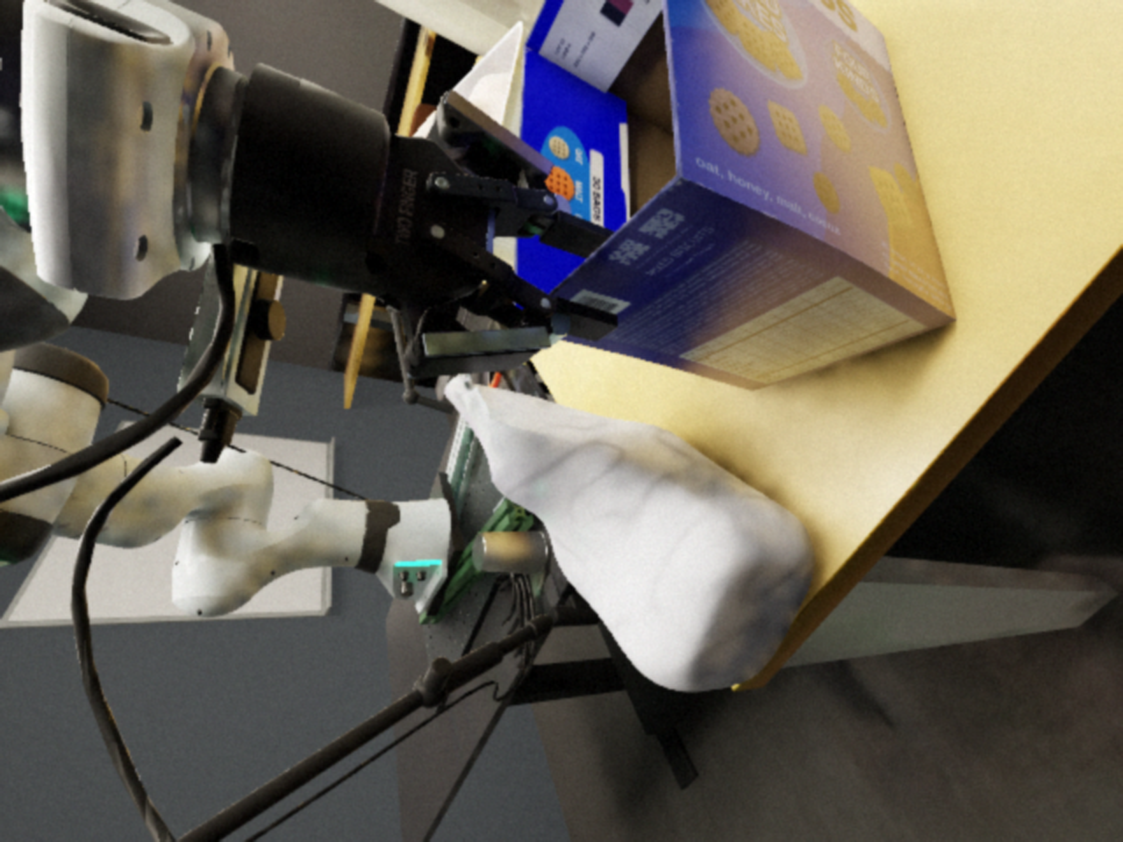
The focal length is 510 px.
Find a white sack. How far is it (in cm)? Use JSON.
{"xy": [713, 588], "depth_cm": 31.5}
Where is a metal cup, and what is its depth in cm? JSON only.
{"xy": [507, 553], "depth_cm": 68.6}
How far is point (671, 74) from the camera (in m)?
0.212
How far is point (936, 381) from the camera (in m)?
0.317
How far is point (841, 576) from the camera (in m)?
0.359
